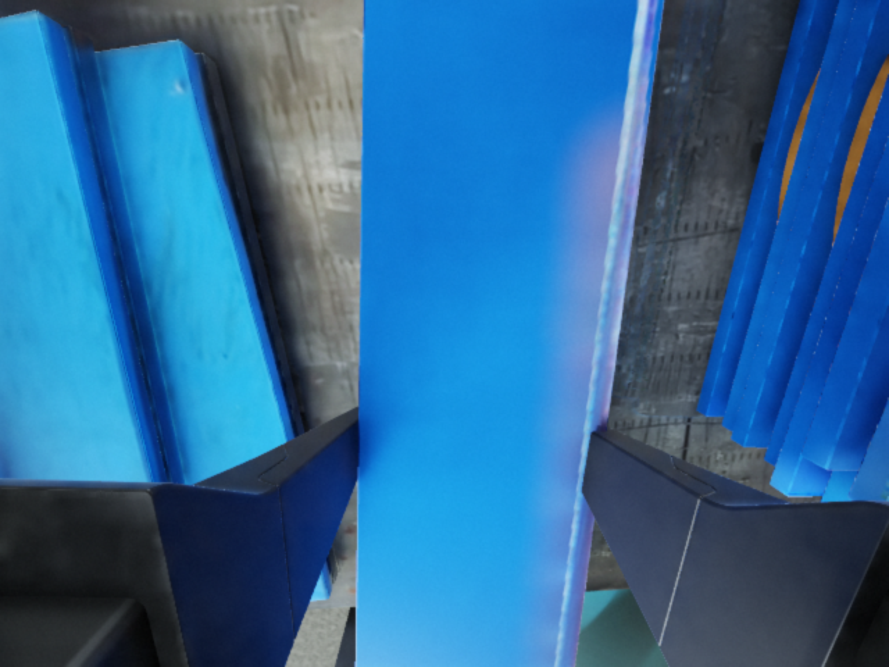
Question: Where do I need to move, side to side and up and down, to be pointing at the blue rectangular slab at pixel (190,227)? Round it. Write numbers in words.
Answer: Left: twelve centimetres and up: seven centimetres

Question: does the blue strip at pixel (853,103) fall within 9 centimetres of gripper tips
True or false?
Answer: False

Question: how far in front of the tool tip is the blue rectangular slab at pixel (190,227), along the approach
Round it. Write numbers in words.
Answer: Five centimetres

